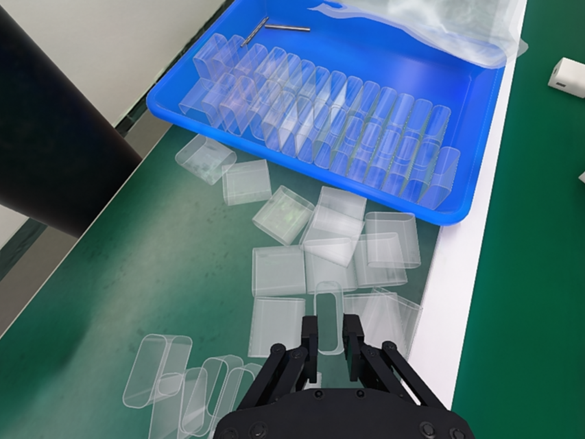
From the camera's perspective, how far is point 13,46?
0.215m

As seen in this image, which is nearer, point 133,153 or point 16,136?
point 16,136

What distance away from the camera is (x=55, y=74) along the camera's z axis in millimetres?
251

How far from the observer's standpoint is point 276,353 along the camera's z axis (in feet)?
0.441

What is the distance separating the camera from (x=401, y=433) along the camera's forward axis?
0.094 m

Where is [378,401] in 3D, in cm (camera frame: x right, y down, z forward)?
(3.4, 7.0, 10.5)

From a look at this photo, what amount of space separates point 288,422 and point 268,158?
207 millimetres

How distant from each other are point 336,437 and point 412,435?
26mm

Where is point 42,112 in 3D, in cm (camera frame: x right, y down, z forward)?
(-19.5, -8.5, 23.8)

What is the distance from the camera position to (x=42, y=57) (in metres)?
0.244

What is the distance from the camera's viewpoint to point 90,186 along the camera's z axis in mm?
299

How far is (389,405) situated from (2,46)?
0.317 meters

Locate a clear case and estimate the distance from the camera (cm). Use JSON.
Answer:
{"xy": [338, 294], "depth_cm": 19.1}

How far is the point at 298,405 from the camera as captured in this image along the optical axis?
10.6 centimetres

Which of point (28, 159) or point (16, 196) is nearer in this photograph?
point (28, 159)

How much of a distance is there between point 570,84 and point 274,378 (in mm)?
439

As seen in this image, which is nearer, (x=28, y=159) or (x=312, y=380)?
(x=312, y=380)

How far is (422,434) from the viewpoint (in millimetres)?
93
